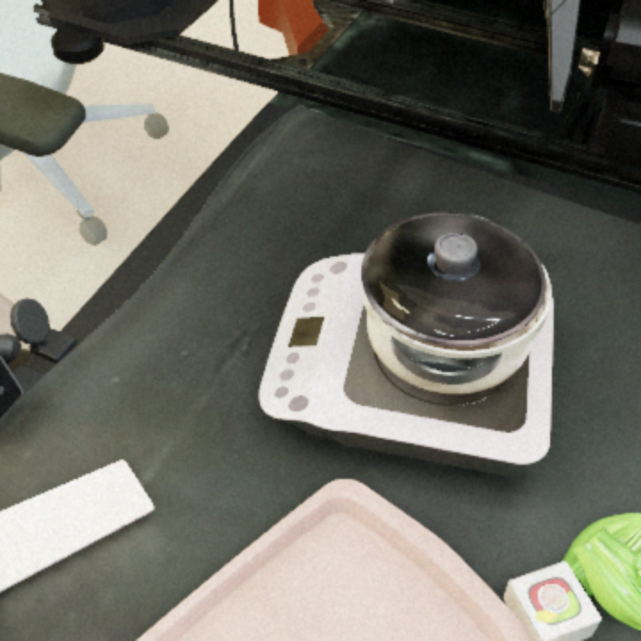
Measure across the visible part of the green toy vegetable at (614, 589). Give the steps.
Physical span ~ 2.7 cm
Edges: (596, 600), (638, 576)
Span in pixels = sqrt((638 - 596)**2 + (600 - 576)**2) = 48 px
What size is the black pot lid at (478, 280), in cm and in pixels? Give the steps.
Physical span ~ 11.3 cm
Edges: (361, 280), (546, 280)
Span in pixels = 546 - 361 = 185 px
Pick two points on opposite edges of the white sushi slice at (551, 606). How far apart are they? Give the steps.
Physical span ~ 3.8 cm
Edges: (524, 624), (582, 588)
Span in pixels = sqrt((582 - 524)**2 + (624 - 588)**2) = 68 px
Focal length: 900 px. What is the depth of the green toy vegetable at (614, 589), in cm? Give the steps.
Distance from the camera = focal length * physical span / span in pixels = 900 * 2.7 / 48 = 50.6 cm
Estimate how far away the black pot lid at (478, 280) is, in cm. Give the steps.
Distance from the camera = focal length * physical span / span in pixels = 900 * 11.3 / 185 = 55.0 cm
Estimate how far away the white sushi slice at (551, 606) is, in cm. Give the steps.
Distance from the camera = focal length * physical span / span in pixels = 900 * 3.8 / 68 = 50.3 cm
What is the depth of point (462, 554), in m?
0.530
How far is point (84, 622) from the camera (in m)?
0.506
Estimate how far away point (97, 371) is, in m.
0.628
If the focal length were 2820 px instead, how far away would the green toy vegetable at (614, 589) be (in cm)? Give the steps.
Distance from the camera = focal length * physical span / span in pixels = 2820 * 2.7 / 48 = 158.6 cm
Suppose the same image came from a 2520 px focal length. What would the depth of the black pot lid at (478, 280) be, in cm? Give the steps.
Distance from the camera = focal length * physical span / span in pixels = 2520 * 11.3 / 185 = 153.9 cm
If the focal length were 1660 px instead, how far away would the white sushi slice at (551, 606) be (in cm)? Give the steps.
Distance from the camera = focal length * physical span / span in pixels = 1660 * 3.8 / 68 = 92.8 cm
